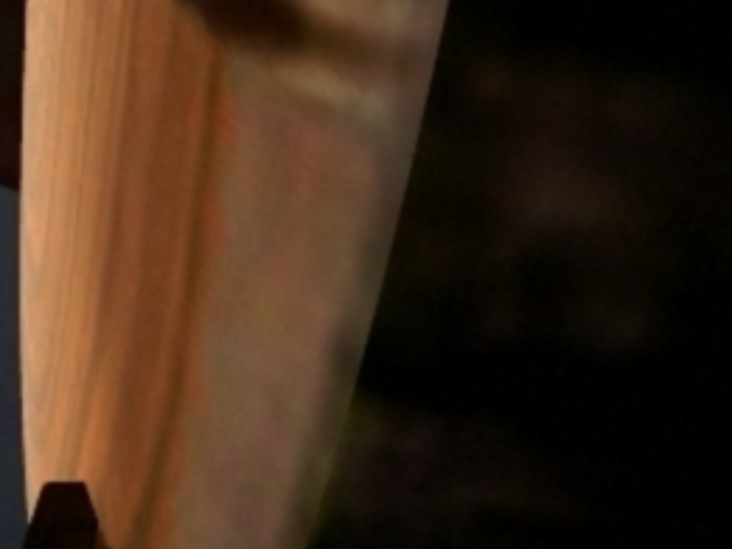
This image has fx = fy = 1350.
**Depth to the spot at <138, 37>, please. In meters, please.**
I'd estimate 0.118 meters.

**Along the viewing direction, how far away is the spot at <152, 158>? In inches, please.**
Maybe 4.4 inches.

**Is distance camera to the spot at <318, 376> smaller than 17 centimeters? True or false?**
True.

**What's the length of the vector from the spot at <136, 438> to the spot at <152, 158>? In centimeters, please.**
Best guess: 2.6 centimeters.

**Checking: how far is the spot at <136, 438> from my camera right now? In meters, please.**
Estimated at 0.120 meters.

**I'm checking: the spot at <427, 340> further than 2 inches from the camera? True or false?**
True.

